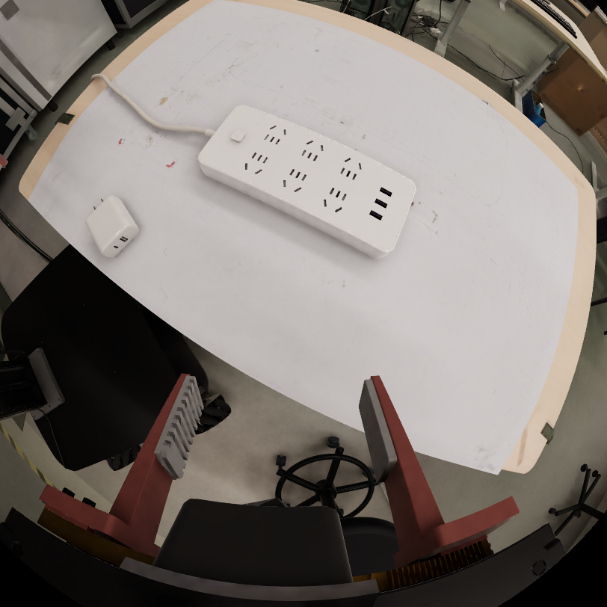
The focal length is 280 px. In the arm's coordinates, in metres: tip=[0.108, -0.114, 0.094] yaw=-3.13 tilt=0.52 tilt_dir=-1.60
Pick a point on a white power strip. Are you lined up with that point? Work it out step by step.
White power strip: at (355, 186)
Where the gripper would land: (282, 349)
Gap right in the picture ≈ 0.070 m
Gap up in the picture ≈ 0.152 m
Picture right, in the arm's axes = (cos(yaw), sin(yaw)) = (cos(-3.13), sin(-3.13)) = (-1.000, -0.012)
Picture up, in the arm's axes = (-sin(yaw), cos(yaw)) = (0.012, -1.000)
Move = gap right × picture right + gap up × picture up = 0.070 × (-1.000, -0.012) + 0.152 × (0.012, -1.000) = (-0.068, -0.153) m
Goal = tip + move = (0.108, -0.114) + (-0.068, -0.153) = (0.040, -0.267) m
Length of the move = √((-0.068)² + (-0.153)²) = 0.167 m
Lined up (within 0.02 m)? 0.167 ≥ 0.02, so no
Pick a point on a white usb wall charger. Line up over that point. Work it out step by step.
White usb wall charger: at (105, 218)
Where the gripper would land: (282, 349)
Gap right in the picture ≈ -0.186 m
Gap up in the picture ≈ 0.125 m
Picture right, in the arm's axes = (cos(yaw), sin(yaw)) = (cos(-3.13), sin(-3.13)) = (-1.000, -0.012)
Picture up, in the arm's axes = (-sin(yaw), cos(yaw)) = (0.012, -1.000)
Move = gap right × picture right + gap up × picture up = -0.186 × (-1.000, -0.012) + 0.125 × (0.012, -1.000) = (0.188, -0.123) m
Goal = tip + move = (0.108, -0.114) + (0.188, -0.123) = (0.296, -0.237) m
Length of the move = √(0.188² + (-0.123)²) = 0.225 m
Already lined up (within 0.02 m)? 0.225 ≥ 0.02, so no
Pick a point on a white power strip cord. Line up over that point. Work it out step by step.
White power strip cord: at (191, 129)
Where the gripper would land: (282, 349)
Gap right in the picture ≈ -0.104 m
Gap up in the picture ≈ 0.234 m
Picture right, in the arm's axes = (cos(yaw), sin(yaw)) = (cos(-3.13), sin(-3.13)) = (-1.000, -0.012)
Picture up, in the arm's axes = (-sin(yaw), cos(yaw)) = (0.012, -1.000)
Move = gap right × picture right + gap up × picture up = -0.104 × (-1.000, -0.012) + 0.234 × (0.012, -1.000) = (0.107, -0.233) m
Goal = tip + move = (0.108, -0.114) + (0.107, -0.233) = (0.215, -0.347) m
Length of the move = √(0.107² + (-0.233)²) = 0.256 m
Already lined up (within 0.02 m)? 0.256 ≥ 0.02, so no
